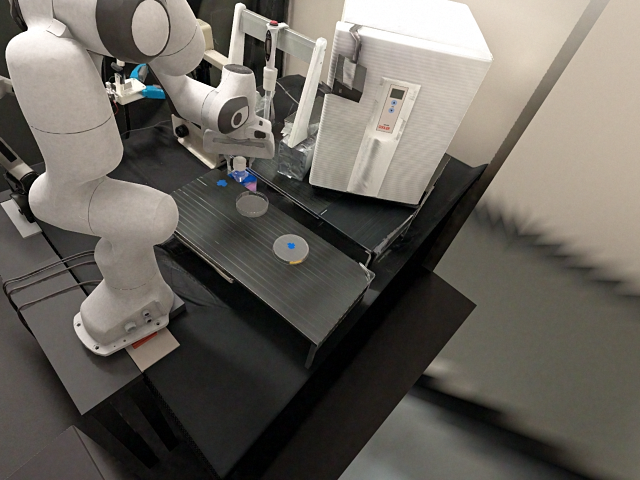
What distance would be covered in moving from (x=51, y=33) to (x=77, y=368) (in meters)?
0.708

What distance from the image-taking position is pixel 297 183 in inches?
44.78

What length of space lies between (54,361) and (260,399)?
0.483 metres

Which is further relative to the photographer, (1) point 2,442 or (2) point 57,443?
(1) point 2,442

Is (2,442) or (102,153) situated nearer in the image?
(102,153)

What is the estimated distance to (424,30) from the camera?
0.834m

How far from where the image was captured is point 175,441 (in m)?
1.348

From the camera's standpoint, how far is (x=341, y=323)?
1.017 meters

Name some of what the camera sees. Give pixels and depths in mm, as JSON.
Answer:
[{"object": "petri dish lid", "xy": [285, 245], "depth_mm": 952}, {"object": "white pipette", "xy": [267, 76], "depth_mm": 996}, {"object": "grey box", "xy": [302, 135], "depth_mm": 1073}, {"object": "clear petri dish", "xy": [251, 199], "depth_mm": 1057}]

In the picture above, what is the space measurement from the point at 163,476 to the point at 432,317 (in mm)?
1395

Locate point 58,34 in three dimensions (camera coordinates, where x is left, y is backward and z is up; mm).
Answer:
(330, -462, 259)

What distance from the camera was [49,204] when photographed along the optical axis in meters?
0.616

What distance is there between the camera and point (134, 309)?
0.824m

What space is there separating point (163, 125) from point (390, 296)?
1.377 meters

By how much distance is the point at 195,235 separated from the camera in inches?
37.06

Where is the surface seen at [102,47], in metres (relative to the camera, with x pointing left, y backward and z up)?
(0.286, -0.482, 0.253)

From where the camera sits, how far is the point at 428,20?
0.882 meters

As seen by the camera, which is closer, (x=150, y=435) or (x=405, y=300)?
(x=150, y=435)
